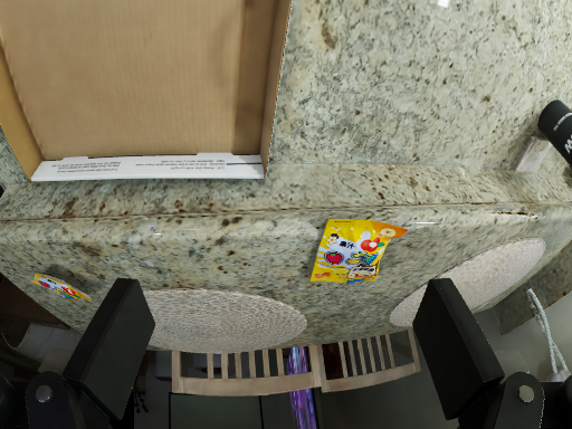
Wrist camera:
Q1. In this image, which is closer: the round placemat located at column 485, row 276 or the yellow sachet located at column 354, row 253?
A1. The yellow sachet

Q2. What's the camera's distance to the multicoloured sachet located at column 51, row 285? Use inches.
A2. 11.9 in

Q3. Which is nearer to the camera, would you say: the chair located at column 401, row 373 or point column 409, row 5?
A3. Point column 409, row 5

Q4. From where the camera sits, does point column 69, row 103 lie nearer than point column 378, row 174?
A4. Yes

